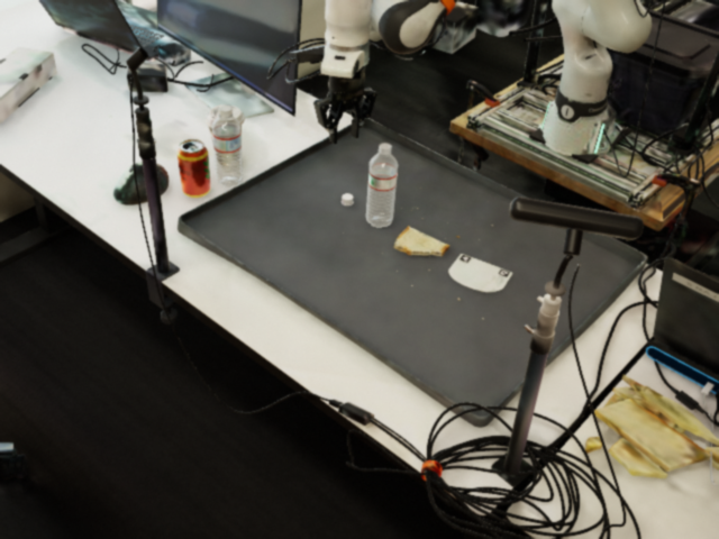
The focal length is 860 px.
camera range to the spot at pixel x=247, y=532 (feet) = 7
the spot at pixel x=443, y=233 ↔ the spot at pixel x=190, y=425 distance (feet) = 3
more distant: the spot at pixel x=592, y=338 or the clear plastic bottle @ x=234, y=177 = clear plastic bottle @ x=234, y=177
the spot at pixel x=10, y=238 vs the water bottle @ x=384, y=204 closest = water bottle @ x=384, y=204
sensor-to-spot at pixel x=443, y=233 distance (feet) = 6
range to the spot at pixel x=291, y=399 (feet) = 8
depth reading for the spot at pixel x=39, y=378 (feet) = 8
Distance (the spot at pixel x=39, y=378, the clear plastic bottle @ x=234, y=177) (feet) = 3
